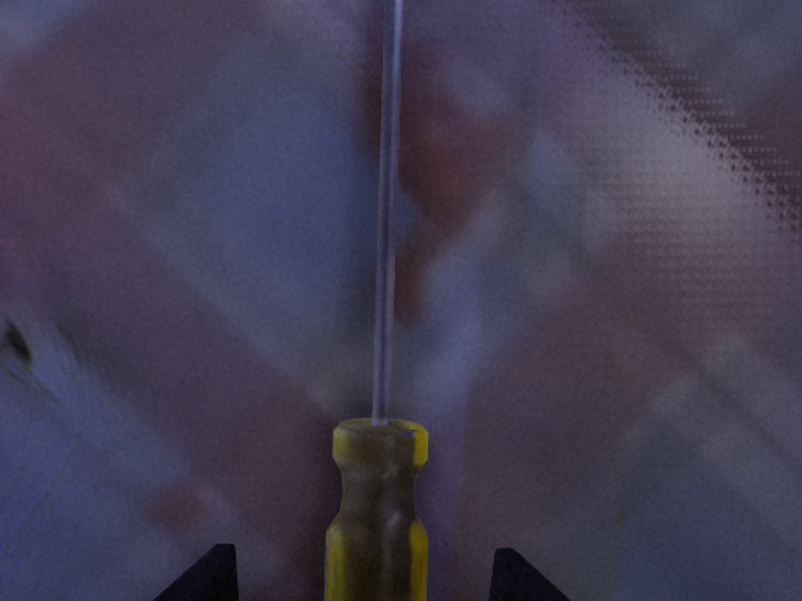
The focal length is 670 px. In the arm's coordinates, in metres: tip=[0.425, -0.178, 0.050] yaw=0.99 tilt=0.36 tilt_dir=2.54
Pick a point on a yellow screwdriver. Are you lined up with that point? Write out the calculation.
Yellow screwdriver: at (376, 501)
Spot straight below the gripper: (364, 559)
Offset right in the image ≈ 0.002 m
Offset up in the image ≈ 0.010 m
Image right, in the arm's axes = (cos(yaw), sin(yaw)) = (cos(0.99), sin(0.99)) = (0.549, 0.836)
Image up, in the arm's axes = (-sin(yaw), cos(yaw)) = (-0.836, 0.549)
Move = offset right × image right + offset up × image up = 0.002 × (0.549, 0.836) + 0.010 × (-0.836, 0.549) = (-0.007, 0.007) m
Target = tip + move = (0.425, -0.178) + (-0.007, 0.007) = (0.418, -0.171) m
Distance to move = √((-0.007)² + 0.007²) = 0.010 m
Lined up (within 0.02 m)? 0.010 < 0.02, so yes
